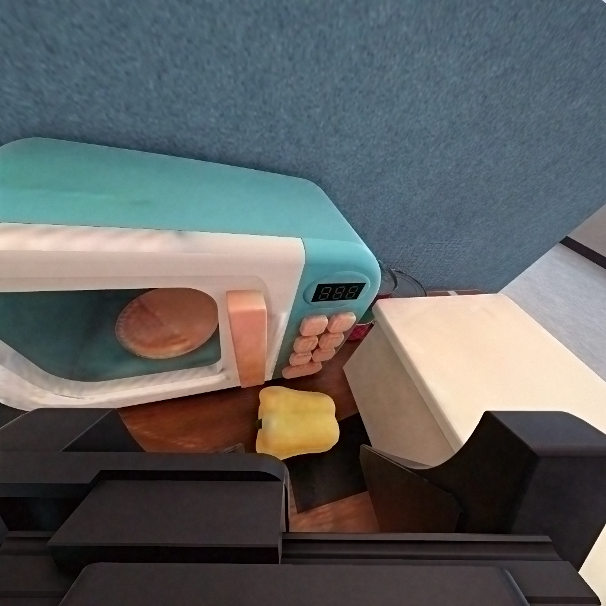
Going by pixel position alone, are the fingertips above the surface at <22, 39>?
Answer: no
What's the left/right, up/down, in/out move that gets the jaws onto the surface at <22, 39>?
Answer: left by 13.6 cm, up by 22.3 cm, forward by 2.7 cm
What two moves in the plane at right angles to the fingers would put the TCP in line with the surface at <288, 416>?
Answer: left by 1.0 cm, up by 1.3 cm
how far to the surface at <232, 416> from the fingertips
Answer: 7.2 cm
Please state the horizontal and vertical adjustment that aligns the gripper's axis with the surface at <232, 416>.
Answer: left by 5.9 cm, down by 1.1 cm
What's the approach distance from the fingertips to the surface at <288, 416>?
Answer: 1.4 cm
